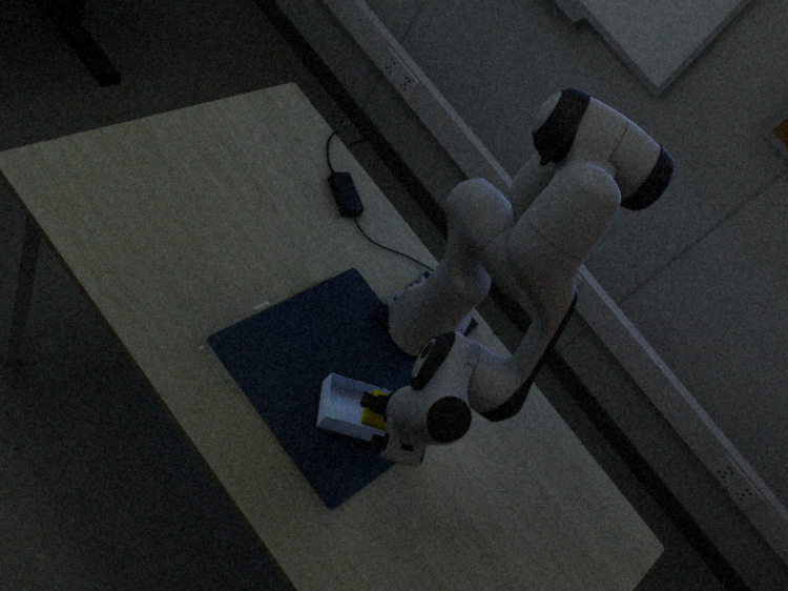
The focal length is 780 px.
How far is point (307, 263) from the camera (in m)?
1.650
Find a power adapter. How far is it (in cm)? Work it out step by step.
Position in the image: (348, 189)
Edges: (336, 171), (354, 216)
Apparent span = √((354 - 336)² + (216 - 171)²) = 48 px
Actual span ≈ 11.5 cm
Distance = focal length × actual span / apparent span = 780 × 11.5 / 48 = 186.9 cm
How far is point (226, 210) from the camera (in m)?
1.621
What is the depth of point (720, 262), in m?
2.304
